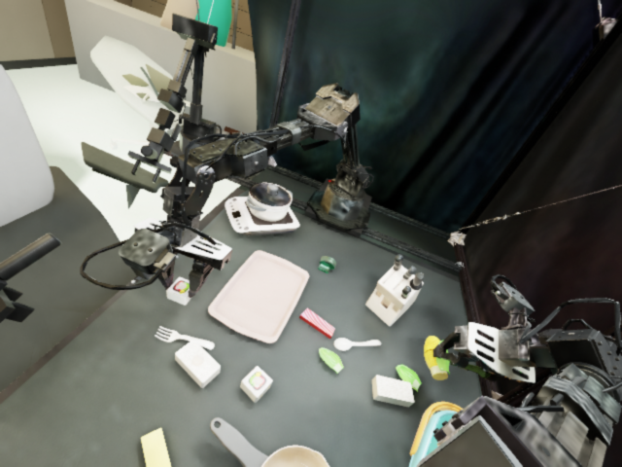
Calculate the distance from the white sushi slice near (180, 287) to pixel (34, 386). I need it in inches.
Approx. 8.9 in.
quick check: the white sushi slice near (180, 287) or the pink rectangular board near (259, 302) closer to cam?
The white sushi slice.
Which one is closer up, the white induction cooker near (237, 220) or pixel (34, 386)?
Pixel (34, 386).
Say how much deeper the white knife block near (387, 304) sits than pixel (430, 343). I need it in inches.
Approx. 4.8 in.
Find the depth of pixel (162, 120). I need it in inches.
Approx. 29.2 in.
